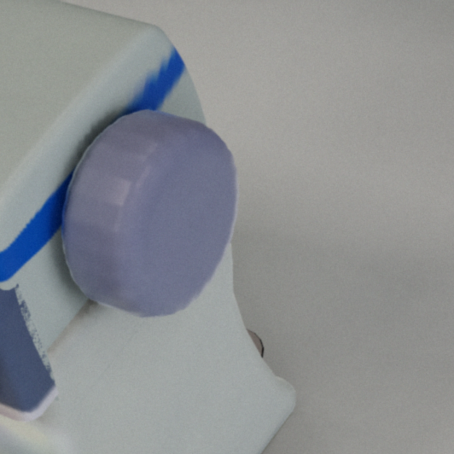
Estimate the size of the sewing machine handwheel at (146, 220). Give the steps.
Physical span ≈ 7.1 cm
Edges: (117, 309), (181, 117)
Apparent span = √((181 − 117)² + (309 − 117)²) = 202 px
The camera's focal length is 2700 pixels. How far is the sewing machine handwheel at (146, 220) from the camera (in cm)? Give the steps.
Depth = focal length × physical span / apparent span = 2700 × 7.1 / 202 = 94.9 cm
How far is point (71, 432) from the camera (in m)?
0.988
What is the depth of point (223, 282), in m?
1.050
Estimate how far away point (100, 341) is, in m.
0.982
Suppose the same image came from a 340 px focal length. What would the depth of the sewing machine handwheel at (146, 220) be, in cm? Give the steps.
Depth = focal length × physical span / apparent span = 340 × 7.1 / 202 = 12.0 cm
